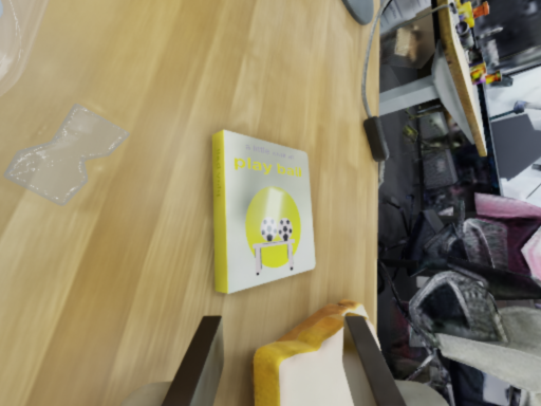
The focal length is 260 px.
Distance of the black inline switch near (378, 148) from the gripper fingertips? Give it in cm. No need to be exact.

31

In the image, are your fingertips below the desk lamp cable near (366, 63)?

yes

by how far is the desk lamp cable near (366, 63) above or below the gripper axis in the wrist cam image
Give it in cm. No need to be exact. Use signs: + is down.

-19

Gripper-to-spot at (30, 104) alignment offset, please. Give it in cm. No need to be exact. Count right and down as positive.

[-10, -9]

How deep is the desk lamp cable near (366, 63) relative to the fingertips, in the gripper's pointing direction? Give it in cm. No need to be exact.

29

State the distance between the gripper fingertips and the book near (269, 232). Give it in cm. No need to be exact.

9

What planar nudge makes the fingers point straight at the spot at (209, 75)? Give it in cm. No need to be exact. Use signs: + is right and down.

[-5, -12]

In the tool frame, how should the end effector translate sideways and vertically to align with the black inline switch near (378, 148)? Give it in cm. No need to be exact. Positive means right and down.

[14, -8]

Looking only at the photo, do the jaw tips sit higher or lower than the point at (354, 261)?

lower

